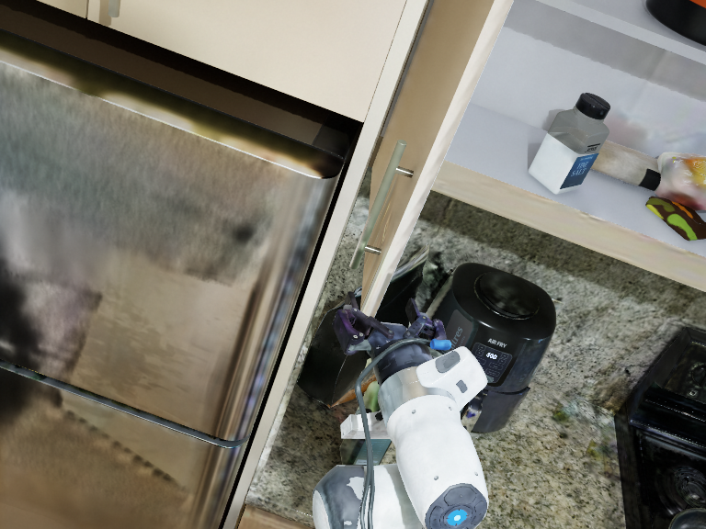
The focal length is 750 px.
How far into the scene is the fridge door near <161, 224>, counting from the camera?
A. 429 mm
B. 201 mm
C. 917 mm
D. 94 mm
C. 917 mm

What's the range from the camera to the cabinet door near <420, 148>?
A. 935 mm
B. 621 mm
C. 1406 mm
D. 2114 mm
A. 935 mm

How much distance separates the camera from pixel <326, 510>?
A. 3000 mm
B. 5709 mm
C. 828 mm
D. 1576 mm
C. 828 mm

Along the viewing direction, how far away is pixel <306, 234>?
A. 1899 mm
B. 895 mm
C. 1304 mm
B. 895 mm

